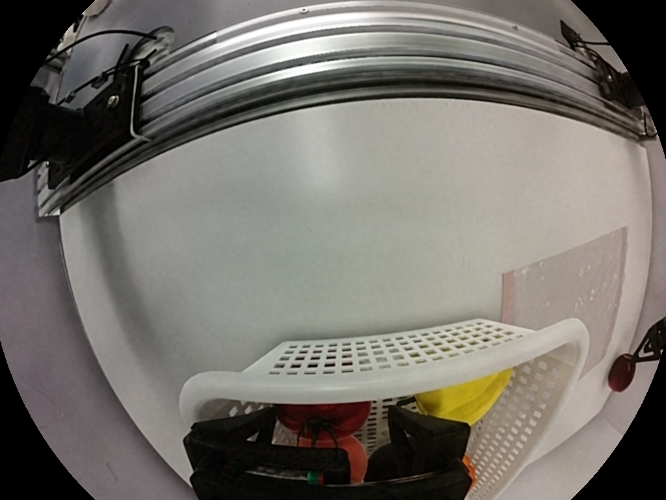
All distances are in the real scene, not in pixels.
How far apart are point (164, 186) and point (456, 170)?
25.9 cm

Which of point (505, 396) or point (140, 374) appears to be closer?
point (505, 396)

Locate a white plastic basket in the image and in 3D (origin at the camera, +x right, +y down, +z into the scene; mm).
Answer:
(366, 385), at (13, 54, 84)

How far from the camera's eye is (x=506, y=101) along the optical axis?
0.179 meters

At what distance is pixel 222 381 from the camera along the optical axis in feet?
0.283

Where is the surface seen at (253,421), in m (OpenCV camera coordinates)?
(-0.043, 0.092, 0.100)

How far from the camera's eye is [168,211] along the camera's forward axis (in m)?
0.180

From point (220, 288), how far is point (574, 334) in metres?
0.262

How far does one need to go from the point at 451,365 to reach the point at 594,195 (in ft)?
1.050

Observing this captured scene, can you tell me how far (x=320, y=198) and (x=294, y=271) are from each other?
0.200 feet

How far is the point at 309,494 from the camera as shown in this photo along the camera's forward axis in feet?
0.154

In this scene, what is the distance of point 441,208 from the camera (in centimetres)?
17.5

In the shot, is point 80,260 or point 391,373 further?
point 80,260

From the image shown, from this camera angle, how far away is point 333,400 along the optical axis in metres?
0.084

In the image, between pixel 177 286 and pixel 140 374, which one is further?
pixel 140 374

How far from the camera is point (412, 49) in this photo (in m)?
0.145

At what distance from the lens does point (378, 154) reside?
0.170 meters

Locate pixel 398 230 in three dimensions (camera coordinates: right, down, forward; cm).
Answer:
(5.1, -1.5, 17.9)
